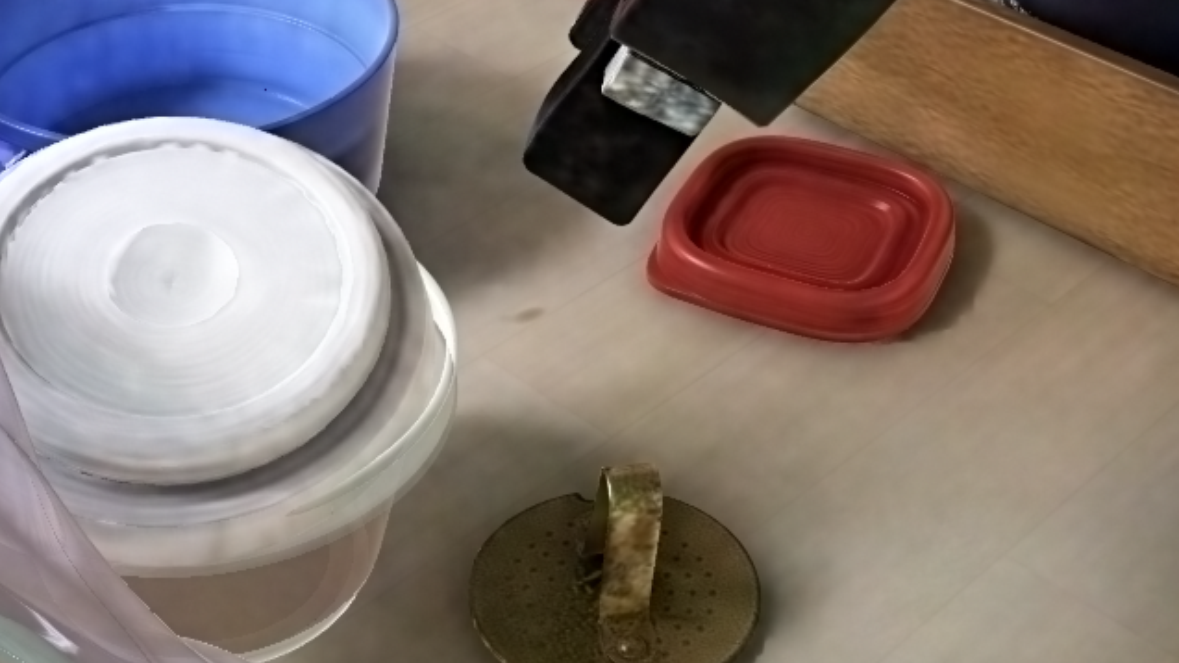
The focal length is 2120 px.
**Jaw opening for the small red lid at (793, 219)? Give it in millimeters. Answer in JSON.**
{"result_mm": 68}

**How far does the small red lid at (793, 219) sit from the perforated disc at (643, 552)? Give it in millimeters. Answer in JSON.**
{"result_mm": 139}

